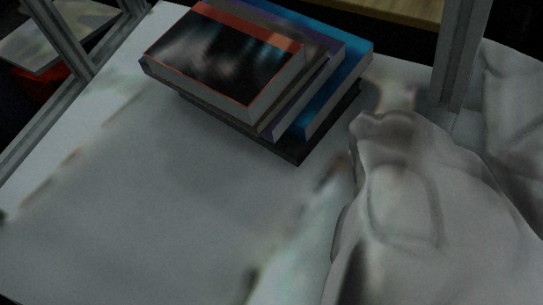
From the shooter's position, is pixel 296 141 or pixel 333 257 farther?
pixel 296 141

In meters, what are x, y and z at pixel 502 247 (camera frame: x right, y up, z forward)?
(0.247, -0.101, 0.509)

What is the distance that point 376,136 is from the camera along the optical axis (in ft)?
2.11

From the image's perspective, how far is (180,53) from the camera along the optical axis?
0.65 meters

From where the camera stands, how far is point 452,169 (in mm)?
602

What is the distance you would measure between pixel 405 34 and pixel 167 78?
4.415 ft

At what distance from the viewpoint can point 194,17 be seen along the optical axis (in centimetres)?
68.5

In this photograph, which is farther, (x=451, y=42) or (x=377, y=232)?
(x=451, y=42)

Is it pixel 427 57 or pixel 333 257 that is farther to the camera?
pixel 427 57

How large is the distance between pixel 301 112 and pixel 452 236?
27.5 centimetres

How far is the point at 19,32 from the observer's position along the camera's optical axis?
3.270ft

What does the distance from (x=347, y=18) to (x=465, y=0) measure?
134.7 centimetres

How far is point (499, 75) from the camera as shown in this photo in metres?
0.70

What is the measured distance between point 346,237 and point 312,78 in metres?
0.24

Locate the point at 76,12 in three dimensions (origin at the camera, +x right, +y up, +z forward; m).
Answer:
(-0.422, 0.302, 1.009)

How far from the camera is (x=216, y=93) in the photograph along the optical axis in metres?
0.61

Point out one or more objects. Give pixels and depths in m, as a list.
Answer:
- book [196,53]: 0.645 m

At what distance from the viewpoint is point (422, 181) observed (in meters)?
0.58
